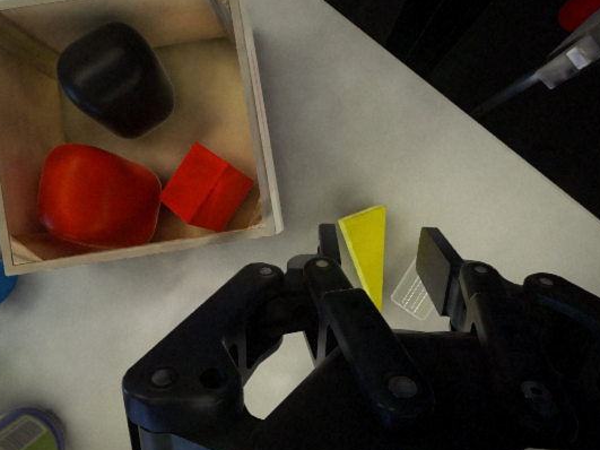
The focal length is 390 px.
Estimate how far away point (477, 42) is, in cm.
100.0
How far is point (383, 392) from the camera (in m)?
0.072
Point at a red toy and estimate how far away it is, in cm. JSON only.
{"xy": [96, 180], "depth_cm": 19.8}
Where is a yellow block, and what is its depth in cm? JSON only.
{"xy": [365, 235], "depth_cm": 21.7}
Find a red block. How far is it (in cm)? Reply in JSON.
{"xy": [193, 200], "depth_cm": 20.7}
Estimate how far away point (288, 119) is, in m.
0.247
